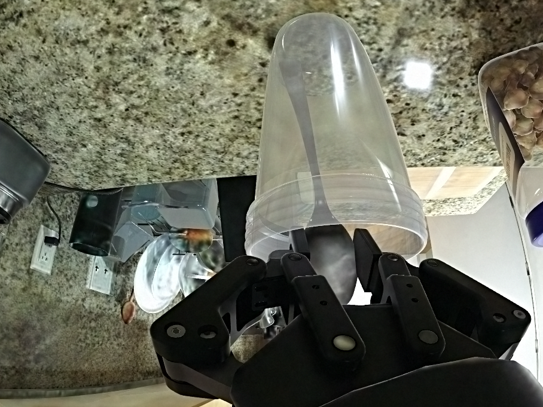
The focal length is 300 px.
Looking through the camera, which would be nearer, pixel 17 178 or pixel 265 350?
pixel 265 350

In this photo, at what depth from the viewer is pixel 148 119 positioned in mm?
332

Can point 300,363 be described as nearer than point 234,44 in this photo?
Yes

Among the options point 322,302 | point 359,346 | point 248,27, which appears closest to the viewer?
point 359,346

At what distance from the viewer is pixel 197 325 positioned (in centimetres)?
8.0

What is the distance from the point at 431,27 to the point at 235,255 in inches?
17.65

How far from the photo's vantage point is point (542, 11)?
0.489 ft

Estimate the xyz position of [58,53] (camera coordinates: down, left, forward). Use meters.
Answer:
(-0.157, 0.220, 0.224)

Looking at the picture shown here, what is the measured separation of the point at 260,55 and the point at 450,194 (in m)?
0.638

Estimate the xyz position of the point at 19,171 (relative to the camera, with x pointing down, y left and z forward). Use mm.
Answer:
(-51, 380, 333)

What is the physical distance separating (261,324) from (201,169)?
0.310 metres

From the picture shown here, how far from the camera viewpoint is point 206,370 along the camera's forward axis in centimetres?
7.3

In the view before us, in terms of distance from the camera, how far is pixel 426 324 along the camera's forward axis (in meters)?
0.074

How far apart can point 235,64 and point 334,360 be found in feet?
0.873

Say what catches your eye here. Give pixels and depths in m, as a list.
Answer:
- tall clear container [317,109]: 0.143 m

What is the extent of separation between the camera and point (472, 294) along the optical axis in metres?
0.095

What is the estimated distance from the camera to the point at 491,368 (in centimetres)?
3.5

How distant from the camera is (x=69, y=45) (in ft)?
0.717
